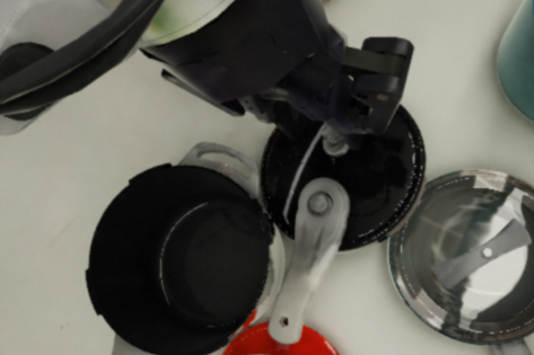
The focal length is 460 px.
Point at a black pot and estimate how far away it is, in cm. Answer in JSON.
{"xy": [163, 240], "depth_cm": 35.7}
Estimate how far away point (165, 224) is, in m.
0.356
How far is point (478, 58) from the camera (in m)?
0.350
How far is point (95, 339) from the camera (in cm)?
35.5
